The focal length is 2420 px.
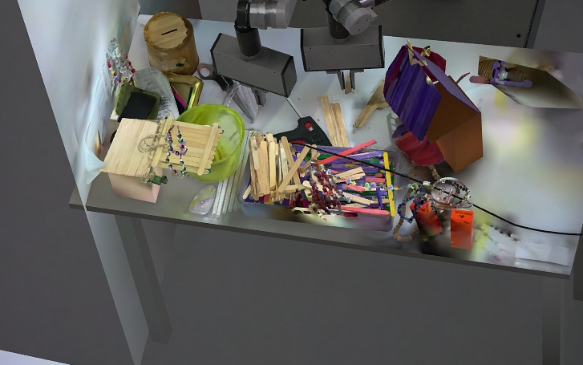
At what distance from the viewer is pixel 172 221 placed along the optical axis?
15.003 feet

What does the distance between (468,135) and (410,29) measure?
712 mm

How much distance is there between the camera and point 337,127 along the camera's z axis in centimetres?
463.0

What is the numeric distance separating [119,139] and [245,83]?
0.263 meters

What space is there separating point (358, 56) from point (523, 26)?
0.697 meters

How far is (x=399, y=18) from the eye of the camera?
5.158 metres

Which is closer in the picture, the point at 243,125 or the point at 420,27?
the point at 243,125

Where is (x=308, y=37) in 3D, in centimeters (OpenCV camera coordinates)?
(3.2, -27.2, 452.1)

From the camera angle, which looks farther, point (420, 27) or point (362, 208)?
point (420, 27)

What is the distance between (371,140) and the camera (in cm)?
452.7

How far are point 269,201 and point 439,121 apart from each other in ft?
1.151

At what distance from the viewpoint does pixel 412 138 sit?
453.0 centimetres

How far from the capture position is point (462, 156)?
4523mm

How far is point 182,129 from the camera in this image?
4541 millimetres

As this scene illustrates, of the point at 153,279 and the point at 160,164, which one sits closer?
the point at 160,164

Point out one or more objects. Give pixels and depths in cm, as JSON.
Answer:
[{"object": "wooden popsicle stick", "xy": [290, 174], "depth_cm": 448.7}, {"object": "small orange box", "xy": [465, 226], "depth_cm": 440.3}]

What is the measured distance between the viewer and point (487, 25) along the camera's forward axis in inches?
201.91

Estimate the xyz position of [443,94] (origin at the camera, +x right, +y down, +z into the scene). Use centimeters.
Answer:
(28.0, -16.3, 446.7)
